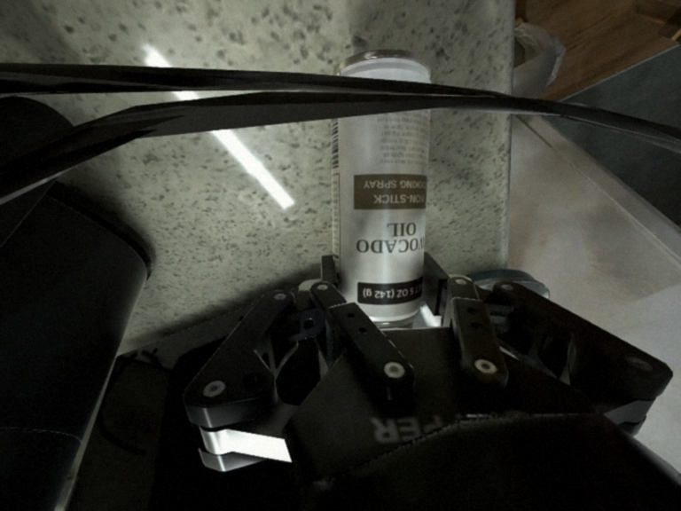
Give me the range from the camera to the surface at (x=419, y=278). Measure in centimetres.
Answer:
Somewhere near 14.9 centimetres.
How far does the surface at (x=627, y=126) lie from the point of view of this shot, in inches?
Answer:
2.8 inches, roughly.
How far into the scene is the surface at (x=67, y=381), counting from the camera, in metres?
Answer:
It's 0.170 metres away.
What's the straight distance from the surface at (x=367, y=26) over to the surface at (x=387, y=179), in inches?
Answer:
About 4.0 inches, straight-line.
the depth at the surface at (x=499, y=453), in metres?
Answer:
About 0.038 metres from the camera.
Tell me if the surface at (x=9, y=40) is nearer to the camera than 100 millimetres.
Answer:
no
